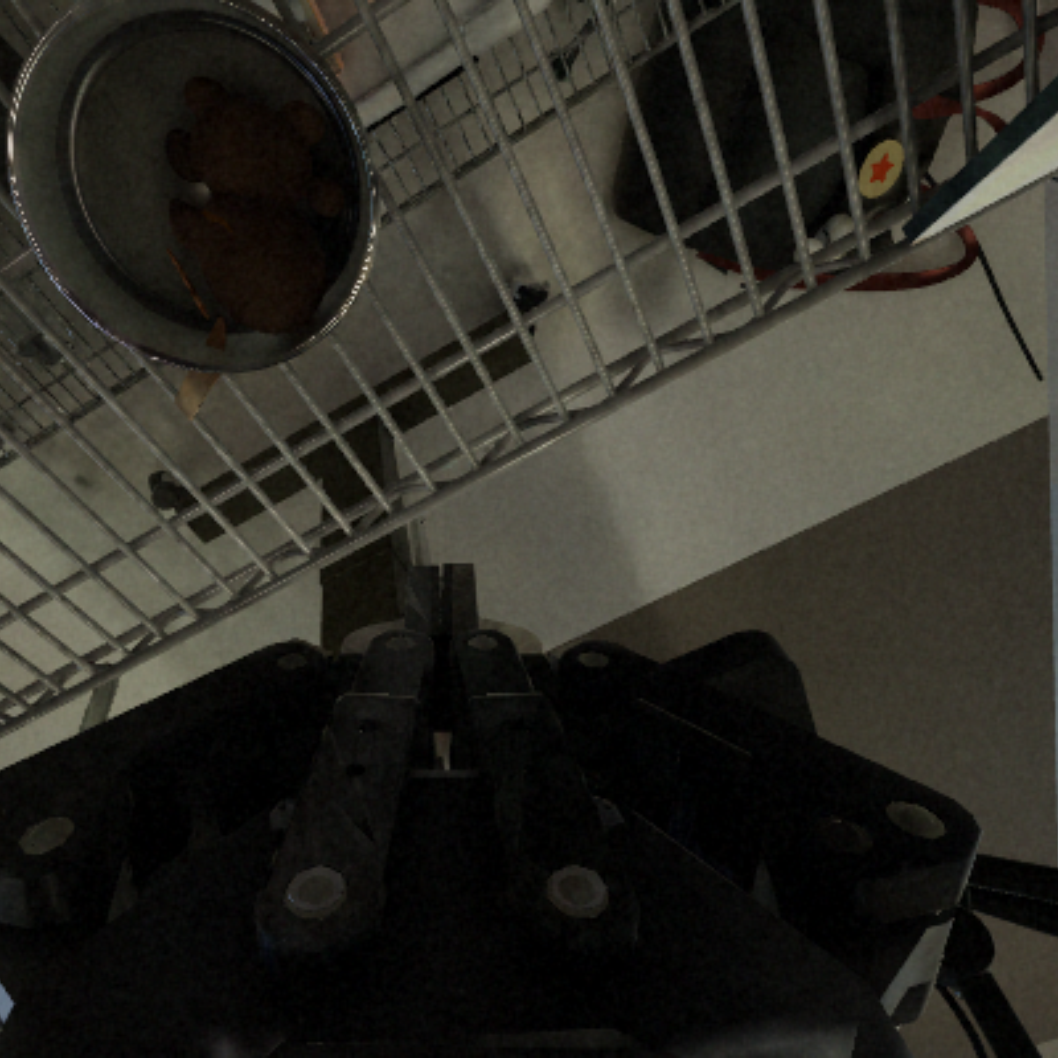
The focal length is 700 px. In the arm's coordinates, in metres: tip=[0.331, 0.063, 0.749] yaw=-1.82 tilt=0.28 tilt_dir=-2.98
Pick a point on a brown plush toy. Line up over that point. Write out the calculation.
Brown plush toy: pixel (231, 152)
Going straight down, the gripper lands at: (363, 178)
Offset right in the image ≈ -0.047 m
Offset up in the image ≈ 0.087 m
Image right, in the arm's axes = (cos(yaw), sin(yaw)) = (cos(-1.82), sin(-1.82)) = (-0.247, -0.969)
Image up, in the arm's axes = (-sin(yaw), cos(yaw)) = (0.969, -0.247)
Move = offset right × image right + offset up × image up = -0.047 × (-0.247, -0.969) + 0.087 × (0.969, -0.247) = (0.096, 0.024) m
Target = tip + move = (0.331, 0.063) + (0.096, 0.024) = (0.427, 0.087) m
Length of the move = √(0.096² + 0.024²) = 0.099 m
Lined up already (within 0.02 m)? 0.099 ≥ 0.02, so no
